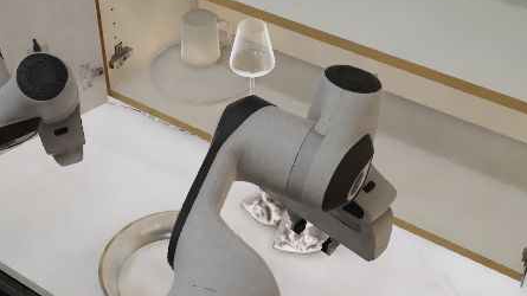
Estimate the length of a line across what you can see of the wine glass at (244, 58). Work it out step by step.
True span ≈ 7.9 cm
Edge pixels: (229, 62), (272, 51)
Apparent span = sqrt((272 - 229)^2 + (62 - 51)^2) = 44 px
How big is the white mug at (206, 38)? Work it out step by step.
True span ≈ 11.3 cm
Edge pixels: (206, 9), (206, 65)
Apparent span = 65 - 9 = 56 px
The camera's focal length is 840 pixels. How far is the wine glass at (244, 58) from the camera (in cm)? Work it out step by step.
Distance = focal length * true span / apparent span = 840 * 7.9 / 44 = 150.8 cm
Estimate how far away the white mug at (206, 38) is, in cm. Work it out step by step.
Distance = focal length * true span / apparent span = 840 * 11.3 / 56 = 169.5 cm
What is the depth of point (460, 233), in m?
1.37
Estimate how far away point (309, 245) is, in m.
1.80
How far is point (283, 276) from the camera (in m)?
1.76
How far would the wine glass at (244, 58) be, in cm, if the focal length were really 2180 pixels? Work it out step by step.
Distance = focal length * true span / apparent span = 2180 * 7.9 / 44 = 391.4 cm
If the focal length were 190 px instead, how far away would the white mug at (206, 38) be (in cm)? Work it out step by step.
Distance = focal length * true span / apparent span = 190 * 11.3 / 56 = 38.3 cm
